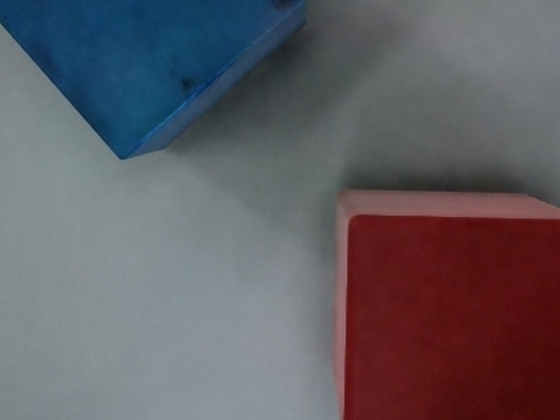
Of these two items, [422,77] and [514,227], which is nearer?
[514,227]

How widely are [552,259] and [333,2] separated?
0.283 feet

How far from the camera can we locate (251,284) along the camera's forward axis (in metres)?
0.218

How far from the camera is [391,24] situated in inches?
8.26

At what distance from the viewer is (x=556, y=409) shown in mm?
170

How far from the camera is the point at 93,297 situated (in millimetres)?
219

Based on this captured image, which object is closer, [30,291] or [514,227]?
[514,227]

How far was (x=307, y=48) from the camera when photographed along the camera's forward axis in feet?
0.692

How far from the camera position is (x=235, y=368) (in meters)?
0.221

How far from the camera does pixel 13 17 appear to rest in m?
0.162

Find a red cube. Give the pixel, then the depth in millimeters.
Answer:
(510,374), 169 millimeters

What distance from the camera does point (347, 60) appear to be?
0.693 ft

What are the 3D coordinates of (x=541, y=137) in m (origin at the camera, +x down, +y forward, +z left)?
(-0.019, 0.213, -0.067)

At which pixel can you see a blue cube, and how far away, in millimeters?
(133,18), 162 millimeters

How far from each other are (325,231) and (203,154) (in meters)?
0.037

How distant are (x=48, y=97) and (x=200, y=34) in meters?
0.068

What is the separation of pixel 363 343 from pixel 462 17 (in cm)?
9.1

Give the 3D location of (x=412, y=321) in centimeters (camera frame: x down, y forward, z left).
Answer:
(2.2, 16.8, -2.7)
